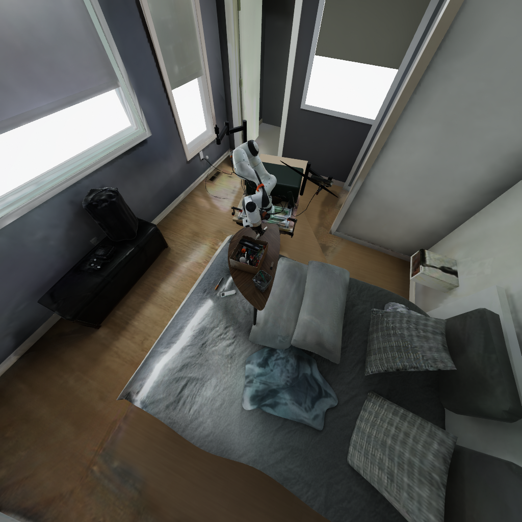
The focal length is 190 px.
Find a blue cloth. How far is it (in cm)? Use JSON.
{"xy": [263, 372], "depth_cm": 139.7}
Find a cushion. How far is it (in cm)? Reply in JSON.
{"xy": [390, 446], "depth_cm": 108.2}
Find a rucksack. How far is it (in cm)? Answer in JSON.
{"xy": [113, 208], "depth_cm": 179.0}
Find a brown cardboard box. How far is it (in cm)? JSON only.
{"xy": [252, 268], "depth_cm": 128.5}
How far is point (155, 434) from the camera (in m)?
1.60
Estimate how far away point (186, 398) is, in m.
1.33
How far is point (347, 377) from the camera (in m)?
1.41
